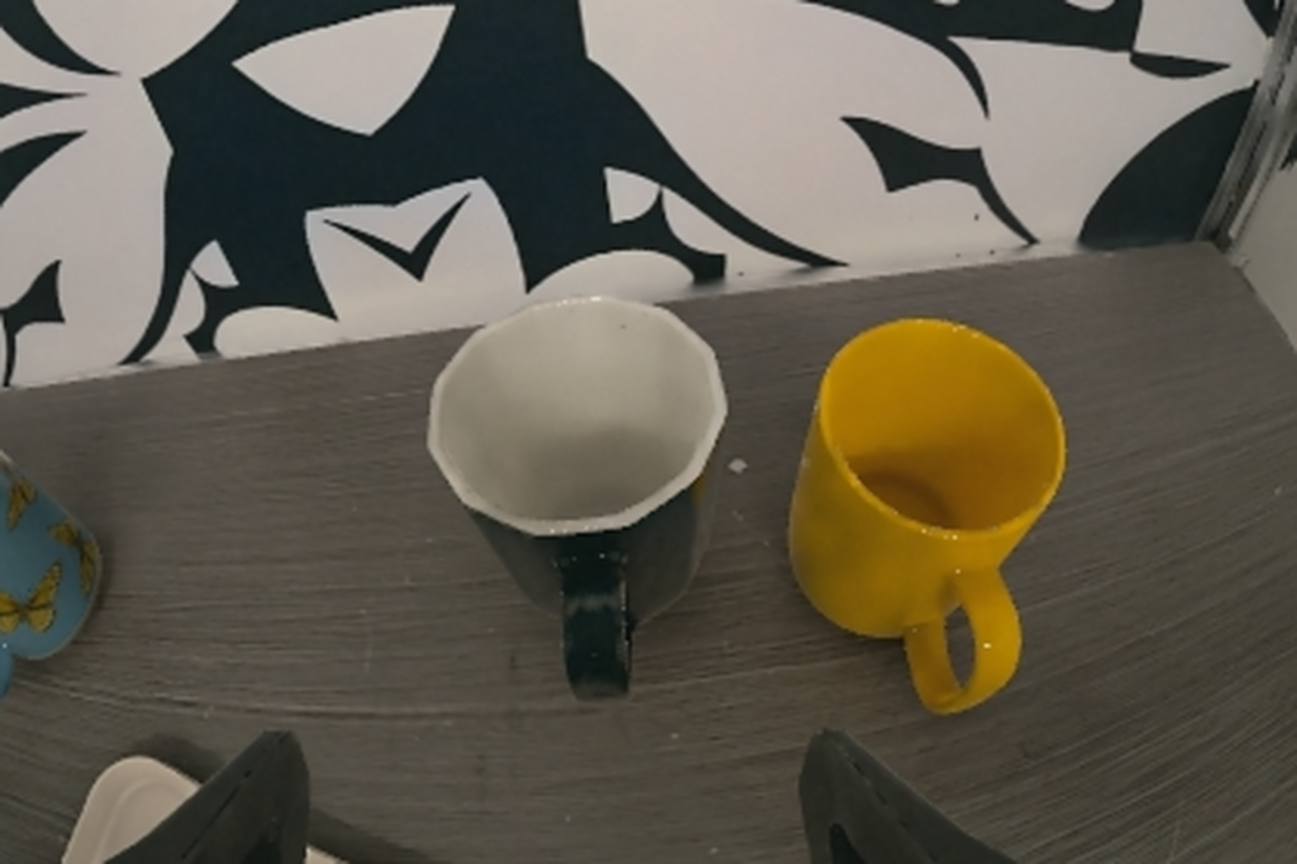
- the dark green mug @ (574, 509) grip opening (centimeters): 7.6
- the dark green mug @ (574, 509) depth estimate (centimeters): 28.6
- the dark green mug @ (574, 509) ↔ the yellow mug @ (930, 478) distance (centimeters): 15.2
- range to the yellow mug @ (930, 478) (centimeters): 26.0
- the dark green mug @ (574, 509) len (centimeters): 10.9
